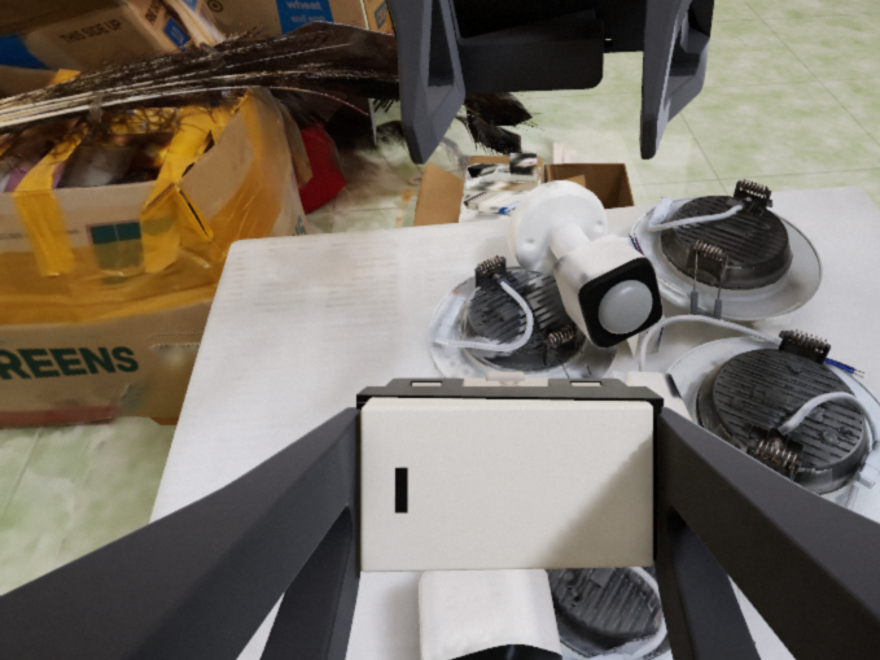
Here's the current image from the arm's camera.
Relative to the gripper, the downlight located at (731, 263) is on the right.
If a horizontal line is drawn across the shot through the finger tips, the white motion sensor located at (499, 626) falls below it.
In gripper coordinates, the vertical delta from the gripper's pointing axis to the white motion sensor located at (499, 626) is 15.4 centimetres down.
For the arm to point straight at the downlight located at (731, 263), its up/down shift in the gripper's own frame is 9.1 centimetres down.
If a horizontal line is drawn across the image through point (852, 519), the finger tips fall above it.
